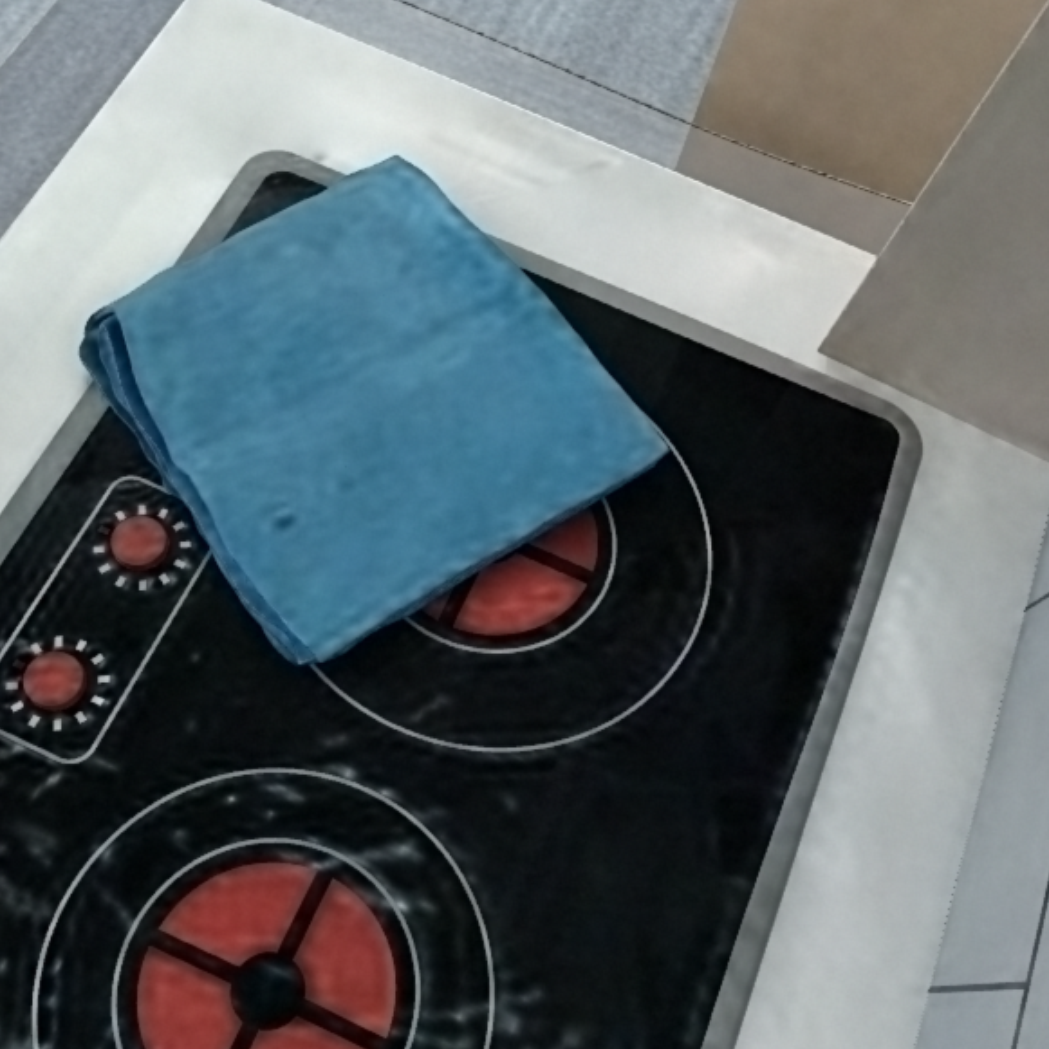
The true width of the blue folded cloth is 10.4 cm.
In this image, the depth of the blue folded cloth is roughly 25.3 cm.
